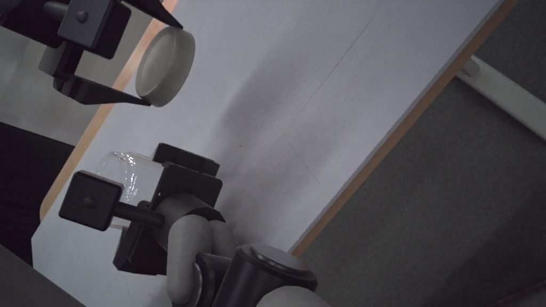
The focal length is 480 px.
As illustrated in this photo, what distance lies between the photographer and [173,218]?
0.425 meters

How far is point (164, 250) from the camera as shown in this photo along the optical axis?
468 millimetres

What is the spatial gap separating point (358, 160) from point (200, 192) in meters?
0.163

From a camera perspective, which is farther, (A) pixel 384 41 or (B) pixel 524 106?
(B) pixel 524 106

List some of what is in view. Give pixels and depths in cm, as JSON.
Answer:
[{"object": "cream white jar lid", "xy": [176, 53], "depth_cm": 45.8}]

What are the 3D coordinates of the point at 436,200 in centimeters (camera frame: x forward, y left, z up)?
(107.2, -36.3, -10.4)

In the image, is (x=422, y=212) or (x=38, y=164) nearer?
(x=422, y=212)

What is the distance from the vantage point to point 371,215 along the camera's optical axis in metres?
1.185

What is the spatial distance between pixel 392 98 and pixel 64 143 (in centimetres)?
182.8

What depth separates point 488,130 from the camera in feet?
3.392

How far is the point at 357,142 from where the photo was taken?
41.5 cm

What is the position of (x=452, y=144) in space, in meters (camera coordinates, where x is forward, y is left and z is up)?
(1.084, -0.403, 0.020)

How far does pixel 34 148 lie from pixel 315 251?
1.285m

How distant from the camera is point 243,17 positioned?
612 millimetres

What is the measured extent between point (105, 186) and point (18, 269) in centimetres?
34.2

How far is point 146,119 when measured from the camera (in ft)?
2.386

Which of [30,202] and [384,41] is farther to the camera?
[30,202]

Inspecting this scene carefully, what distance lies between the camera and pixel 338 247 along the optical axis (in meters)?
1.228
